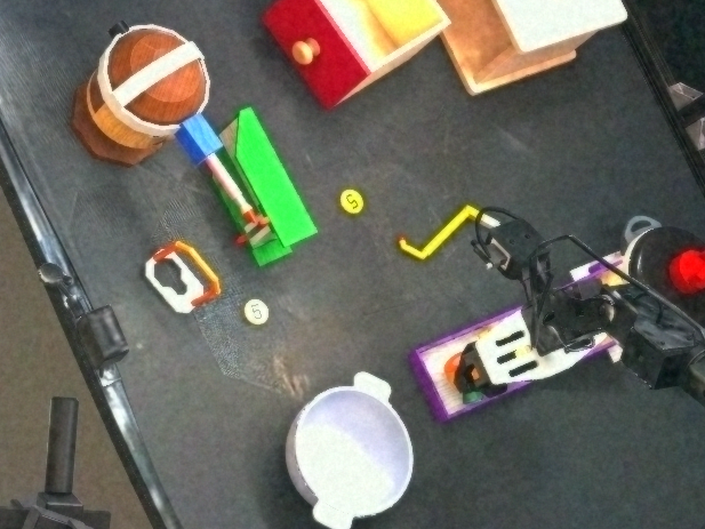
Report the depth value at the stick at 430,248.
1.98m
So how far away from us is the bowl at 346,457 in this picture?
1.87m
how far away is the point at 651,258 from the camera in this shot
2.02m
Work out which of the elongated octagonal ring at 170,296 and the point at 670,131 is closer to the camera.
The elongated octagonal ring at 170,296
What's the distance to the blue block at 207,139 from the camera position?
1.78m
distance camera the point at 613,439
2.02m
At what distance from the camera does the point at 393,373 appear?
1.93m
Depth to the point at 408,504, please.
1.89m
